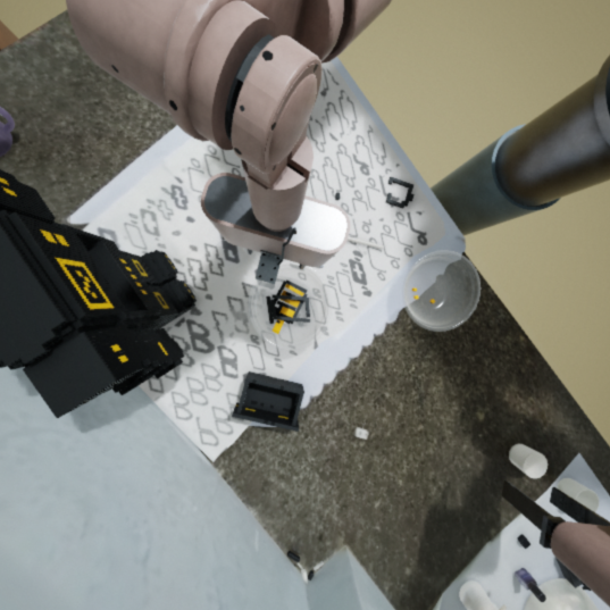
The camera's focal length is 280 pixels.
Prompt: If I'm looking through this camera, how far away is point (x=274, y=47) (centimetres)? No need to be exact.
Response: 11 centimeters.

Prompt: Distance of point (x=501, y=170) from the lens (centimetres)? No need to be exact.
Response: 55 centimeters.

Prompt: How far away does point (x=18, y=219) sit from the point where this was shot (centimetres)? No need to be exact.
Response: 24 centimeters.

Prompt: distance from camera to the black box at (x=261, y=401) (centimetres)? No need to be exact.
Response: 55 centimeters.

Prompt: how far is it the white cylinder at (x=521, y=457) to the white scalloped sheet at (x=367, y=325)
Use centimetres. No need to be exact.
Response: 40 centimeters.

